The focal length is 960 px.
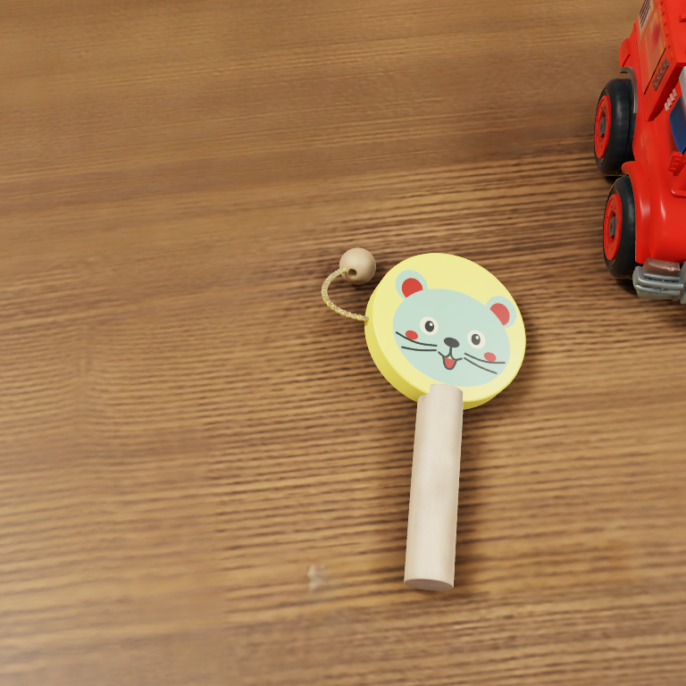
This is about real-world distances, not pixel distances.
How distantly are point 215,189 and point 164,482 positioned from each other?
0.362 feet

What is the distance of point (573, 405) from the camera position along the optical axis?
29.3 centimetres

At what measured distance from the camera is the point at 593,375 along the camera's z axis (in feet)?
0.979

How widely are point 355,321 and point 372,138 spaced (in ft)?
0.257

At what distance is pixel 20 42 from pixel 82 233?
101mm

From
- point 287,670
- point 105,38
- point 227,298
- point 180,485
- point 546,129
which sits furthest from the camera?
point 105,38

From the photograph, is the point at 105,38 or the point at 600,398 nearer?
the point at 600,398

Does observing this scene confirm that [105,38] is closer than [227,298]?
No

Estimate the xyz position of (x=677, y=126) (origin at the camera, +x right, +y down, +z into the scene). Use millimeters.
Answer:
(96, -62, 277)

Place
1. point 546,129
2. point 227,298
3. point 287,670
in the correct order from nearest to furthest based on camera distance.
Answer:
point 287,670 → point 227,298 → point 546,129

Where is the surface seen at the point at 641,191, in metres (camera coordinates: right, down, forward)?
(0.090, -0.045, 0.287)

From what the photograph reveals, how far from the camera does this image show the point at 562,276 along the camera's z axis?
1.041ft

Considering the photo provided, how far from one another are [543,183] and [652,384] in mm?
84

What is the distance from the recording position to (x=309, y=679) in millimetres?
254

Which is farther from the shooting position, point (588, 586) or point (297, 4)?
point (297, 4)

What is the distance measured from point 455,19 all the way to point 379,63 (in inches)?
1.54

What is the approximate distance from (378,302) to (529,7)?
0.552 ft

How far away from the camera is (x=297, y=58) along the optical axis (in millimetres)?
370

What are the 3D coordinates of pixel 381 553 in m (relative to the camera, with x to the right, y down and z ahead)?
(0.011, 0.059, 0.271)

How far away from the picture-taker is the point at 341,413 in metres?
0.293

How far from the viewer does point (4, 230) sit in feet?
1.085

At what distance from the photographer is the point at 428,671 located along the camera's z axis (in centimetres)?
25.5

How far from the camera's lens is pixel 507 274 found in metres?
0.318
